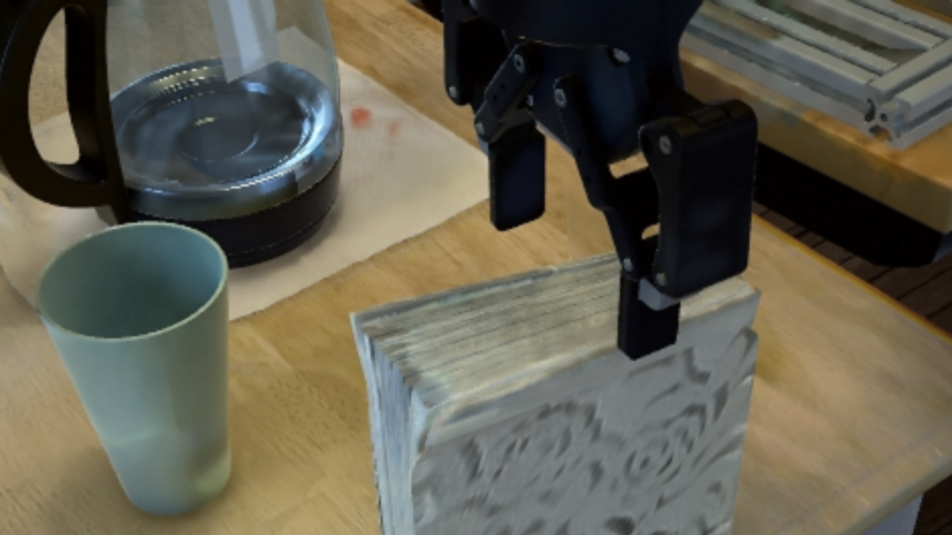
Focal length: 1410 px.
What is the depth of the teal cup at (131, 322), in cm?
69.2
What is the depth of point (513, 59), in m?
0.47
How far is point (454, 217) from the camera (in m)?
0.87
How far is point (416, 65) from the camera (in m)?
1.01
